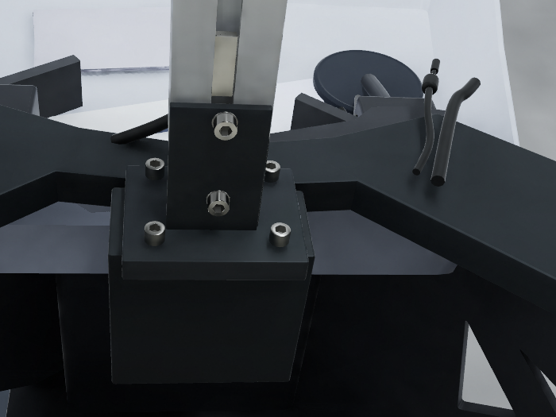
viewer distance to point 130,141 ... 0.389 m
camera range to point 265,222 ... 0.350 m
Euclidean point 265,222–point 293,256 ... 0.022 m
point 434,128 observed depth ... 0.429 m
point 452,238 z distance from camera ... 0.376 m
viewer distance to point 516,246 ... 0.369 m
distance between point 114,276 and point 452,238 ... 0.150 m
